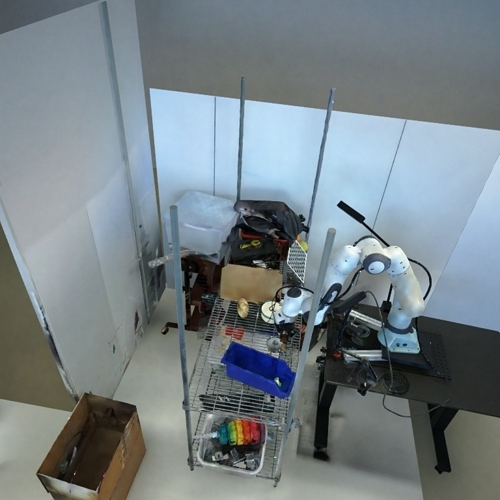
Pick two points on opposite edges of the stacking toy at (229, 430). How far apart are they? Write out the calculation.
Real size ≈ 11.5 cm
Edge pixels: (229, 422), (229, 443)
Size in the image = 443 − 422 = 21 px
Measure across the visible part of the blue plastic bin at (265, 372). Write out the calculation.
Real size ≈ 17.5 cm
Edge pixels: (251, 386), (265, 353)
Size in the image = √((265 − 251)² + (386 − 353)²) = 36 px
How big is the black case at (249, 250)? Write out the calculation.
Real size ≈ 26.8 cm
Edge pixels: (231, 253), (275, 246)
Size in the image = √((275 − 231)² + (253 − 246)²) = 45 px
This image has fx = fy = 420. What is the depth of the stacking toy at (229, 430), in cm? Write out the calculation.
Depth = focal length × real size / size in the image = 420 × 11.5 / 21 = 230.0 cm
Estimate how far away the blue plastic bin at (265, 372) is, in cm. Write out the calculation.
Depth = focal length × real size / size in the image = 420 × 17.5 / 36 = 204.2 cm
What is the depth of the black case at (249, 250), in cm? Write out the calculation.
Depth = focal length × real size / size in the image = 420 × 26.8 / 45 = 250.1 cm
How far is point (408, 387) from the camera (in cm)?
206.1
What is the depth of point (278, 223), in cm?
261.6
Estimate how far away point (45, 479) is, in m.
1.946
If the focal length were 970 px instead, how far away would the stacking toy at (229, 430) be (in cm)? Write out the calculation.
Depth = focal length × real size / size in the image = 970 × 11.5 / 21 = 531.2 cm
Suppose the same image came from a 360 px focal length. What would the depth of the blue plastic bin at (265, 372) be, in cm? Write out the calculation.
Depth = focal length × real size / size in the image = 360 × 17.5 / 36 = 175.0 cm
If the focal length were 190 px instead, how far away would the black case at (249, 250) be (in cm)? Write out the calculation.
Depth = focal length × real size / size in the image = 190 × 26.8 / 45 = 113.2 cm
